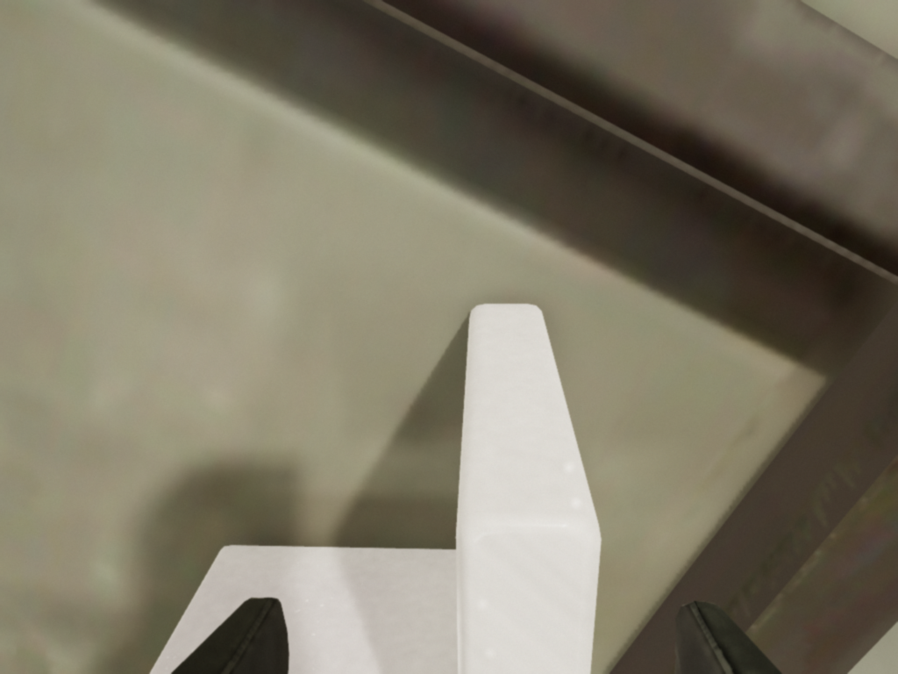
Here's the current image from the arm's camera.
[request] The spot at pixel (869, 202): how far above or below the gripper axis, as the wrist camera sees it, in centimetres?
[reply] The up/down offset of the spot at pixel (869, 202) from the tool axis, in the end effector's frame, is 5cm up.
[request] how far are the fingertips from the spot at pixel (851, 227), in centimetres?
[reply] The spot at pixel (851, 227) is located 10cm from the end effector's fingertips.
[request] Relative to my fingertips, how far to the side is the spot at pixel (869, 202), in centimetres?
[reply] The horizontal offset in the image from the tool tip to the spot at pixel (869, 202) is 7cm to the right.
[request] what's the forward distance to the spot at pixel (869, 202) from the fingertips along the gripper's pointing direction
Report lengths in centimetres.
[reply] The remaining forward travel before the fingers are even with the spot at pixel (869, 202) is 5cm.
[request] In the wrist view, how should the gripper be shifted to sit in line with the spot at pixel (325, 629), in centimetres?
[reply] Getting the TCP in line with the spot at pixel (325, 629) takes 4cm to the left and 5cm down.
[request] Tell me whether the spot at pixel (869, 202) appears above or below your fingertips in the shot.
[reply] The spot at pixel (869, 202) appears above the fingertips in the shot.
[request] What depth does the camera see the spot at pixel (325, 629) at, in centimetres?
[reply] Measured from the camera, the spot at pixel (325, 629) is 16cm away.
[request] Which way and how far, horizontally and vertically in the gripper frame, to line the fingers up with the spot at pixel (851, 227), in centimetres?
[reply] The in-plane displacement from the gripper axis to the spot at pixel (851, 227) amounts to 7cm to the right and 5cm up.
